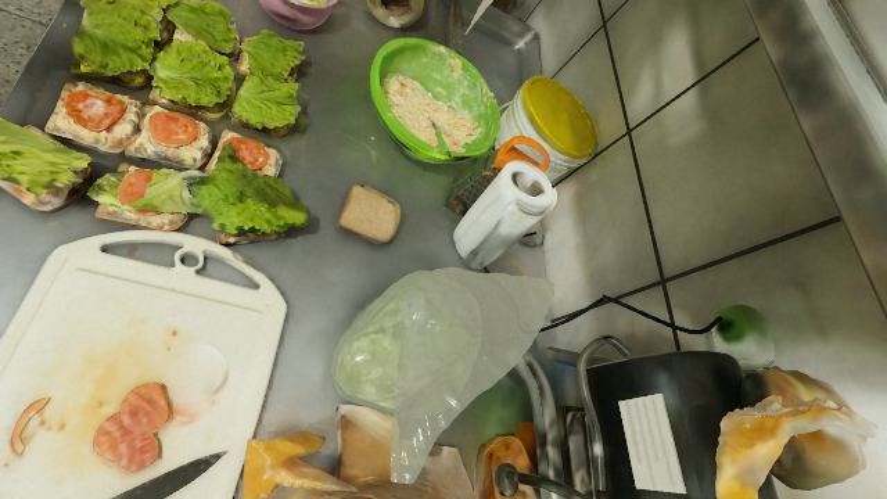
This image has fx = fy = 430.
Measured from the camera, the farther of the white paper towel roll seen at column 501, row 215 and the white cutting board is the white paper towel roll.
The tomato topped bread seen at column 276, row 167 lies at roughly 67.6 centimeters from the camera.
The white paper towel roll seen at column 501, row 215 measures 9.8 centimeters across.
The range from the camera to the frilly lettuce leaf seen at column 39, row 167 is 47.7 centimeters.
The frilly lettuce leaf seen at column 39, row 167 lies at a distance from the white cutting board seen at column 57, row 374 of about 23.2 centimeters.
